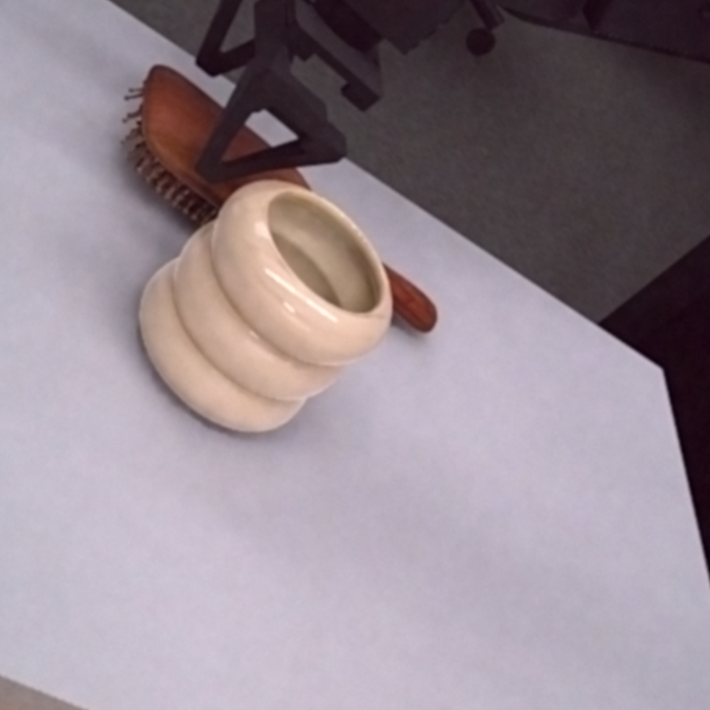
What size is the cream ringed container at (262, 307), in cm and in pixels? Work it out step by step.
True span ~ 12.8 cm
Opposite edges: (178, 396), (352, 222)
Span in pixels = sqrt((352 - 178)**2 + (396 - 222)**2) = 246 px
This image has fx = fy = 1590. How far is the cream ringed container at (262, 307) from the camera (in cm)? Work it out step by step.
Distance from the camera = focal length * true span / span in pixels = 1590 * 12.8 / 246 = 82.7 cm
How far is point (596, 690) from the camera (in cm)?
92.2
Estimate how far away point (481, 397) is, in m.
1.02
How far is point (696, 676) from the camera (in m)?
1.01
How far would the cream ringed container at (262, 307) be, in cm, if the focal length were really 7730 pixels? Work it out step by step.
Distance from the camera = focal length * true span / span in pixels = 7730 * 12.8 / 246 = 402.2 cm
